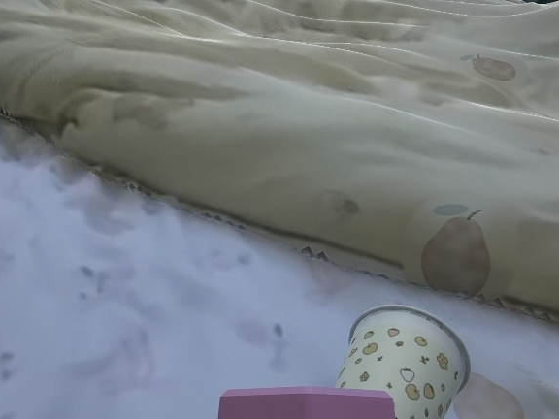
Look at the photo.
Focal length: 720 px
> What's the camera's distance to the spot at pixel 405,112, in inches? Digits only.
26.5
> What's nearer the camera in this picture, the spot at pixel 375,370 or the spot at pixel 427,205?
spot at pixel 375,370
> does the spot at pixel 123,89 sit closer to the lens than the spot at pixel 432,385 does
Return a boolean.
False
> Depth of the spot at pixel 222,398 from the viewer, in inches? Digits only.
8.0
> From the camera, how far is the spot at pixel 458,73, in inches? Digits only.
34.0
